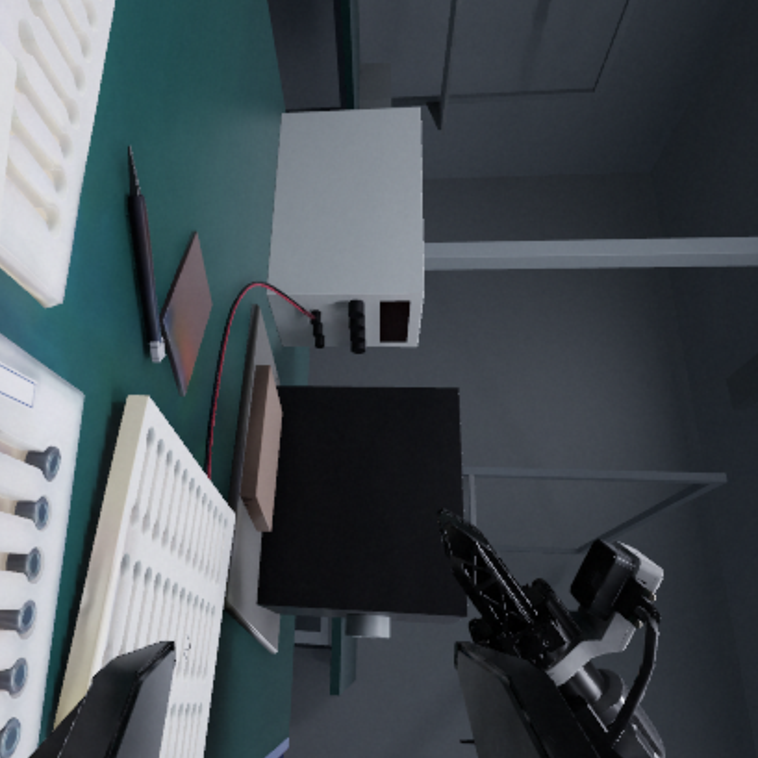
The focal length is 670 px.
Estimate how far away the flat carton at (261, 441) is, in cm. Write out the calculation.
True span: about 14.7 cm
Opposite edges: (254, 527), (269, 365)
Apparent span = sqrt((269 - 254)^2 + (527 - 365)^2) = 163 px
Distance from the camera = focal length * true span / apparent span = 670 * 14.7 / 163 = 60.4 cm
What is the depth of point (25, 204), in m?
0.217
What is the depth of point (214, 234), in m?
0.487
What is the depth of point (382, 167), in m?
0.754
